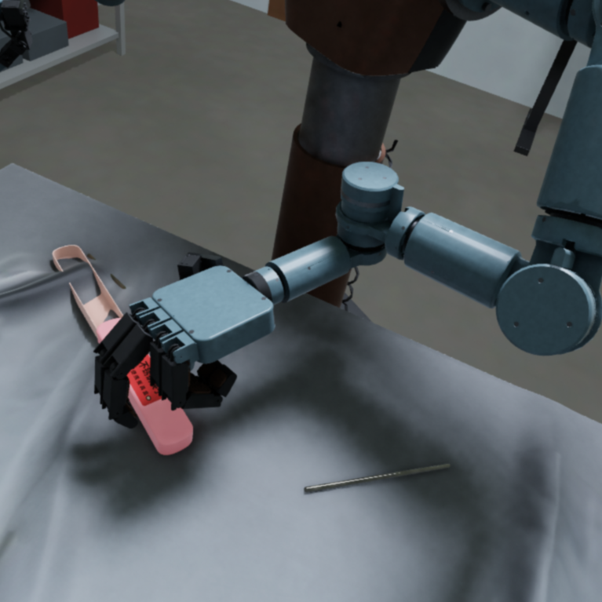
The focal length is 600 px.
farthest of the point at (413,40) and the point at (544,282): the point at (413,40)
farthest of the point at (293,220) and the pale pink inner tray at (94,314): the point at (293,220)
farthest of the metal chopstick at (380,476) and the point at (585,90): the metal chopstick at (380,476)
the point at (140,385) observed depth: 70.8 centimetres
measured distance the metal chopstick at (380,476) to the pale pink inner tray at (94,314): 41.5 centimetres
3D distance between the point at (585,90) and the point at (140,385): 54.8 centimetres
